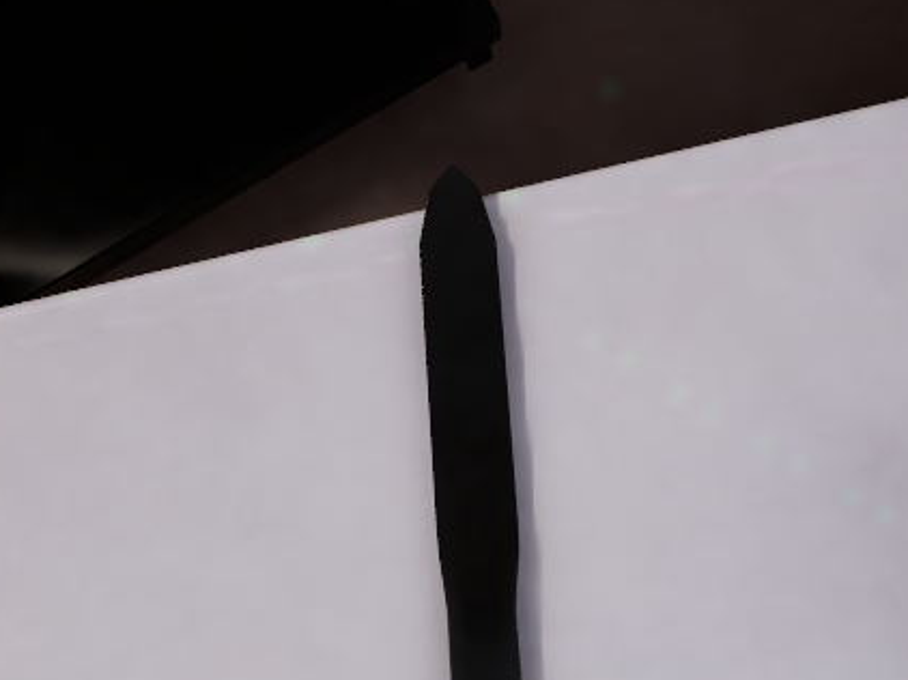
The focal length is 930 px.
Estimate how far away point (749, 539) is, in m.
0.19
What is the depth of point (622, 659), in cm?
19.4
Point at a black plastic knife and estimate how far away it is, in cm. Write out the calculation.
Location: (478, 392)
Edges: (438, 546), (518, 542)
Size in pixels = √((518 - 438)² + (546 - 542)²) = 80 px
True size ≈ 1.6 cm
Distance from the camera = focal length · true size / size in pixels = 930 · 1.6 / 80 = 18.6 cm
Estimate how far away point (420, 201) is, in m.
1.05
